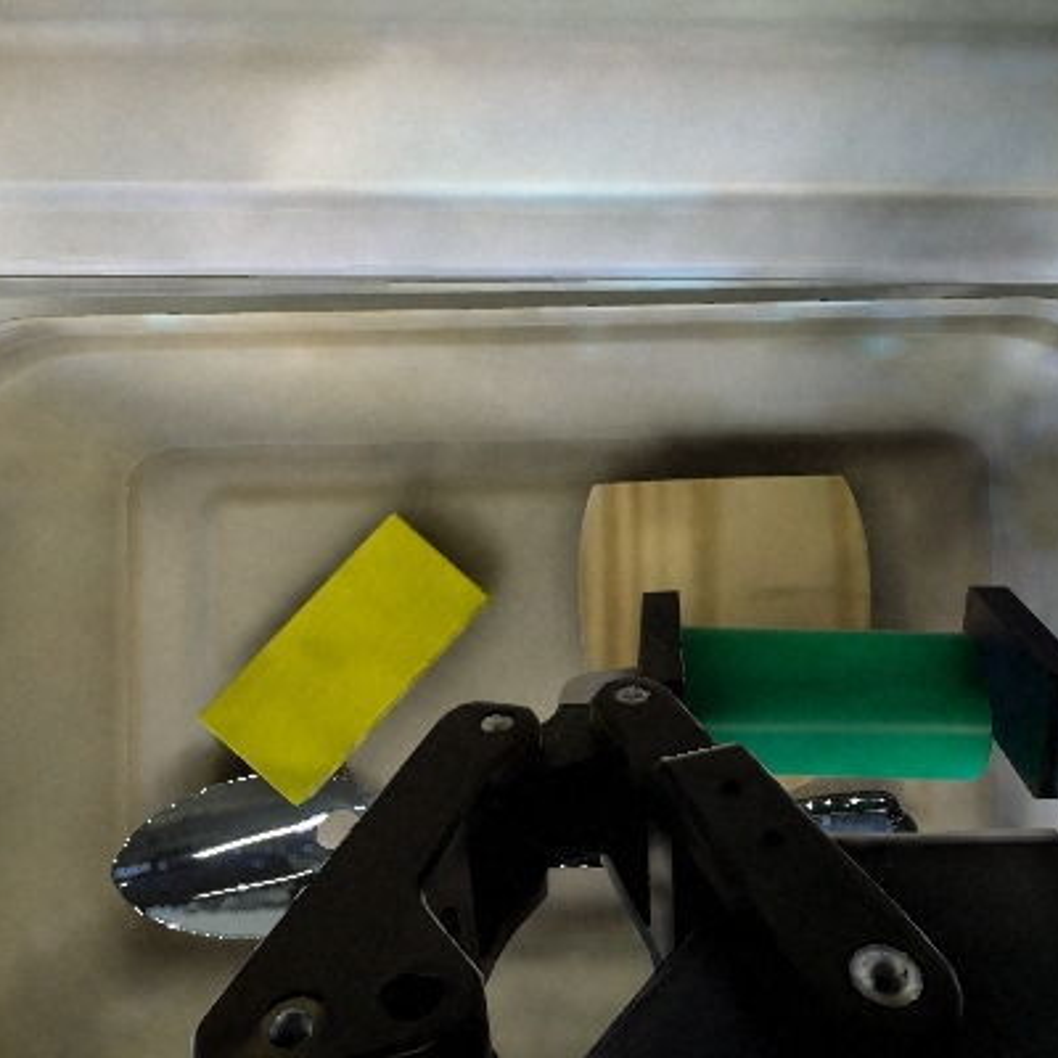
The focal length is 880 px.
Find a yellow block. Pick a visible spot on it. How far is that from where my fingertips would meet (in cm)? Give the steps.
Where the fingertips would meet: pixel (814, 630), depth ≈ 17.2 cm
Yellow block: pixel (408, 607), depth ≈ 18.7 cm
Forward = object depth - fingertip depth = 18.7 - 17.2 = 1.5 cm
Right of the fingertips ≈ -8.3 cm
Down from the fingertips ≈ -0.3 cm
Total distance = sqrt(forward^2 + right^2 + down^2) = sqrt(1.5^2 + (-8.3)^2 + (-0.3)^2) = 8.4 cm
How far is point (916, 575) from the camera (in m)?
0.204
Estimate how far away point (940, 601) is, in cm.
20.5
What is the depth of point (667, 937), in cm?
10.4
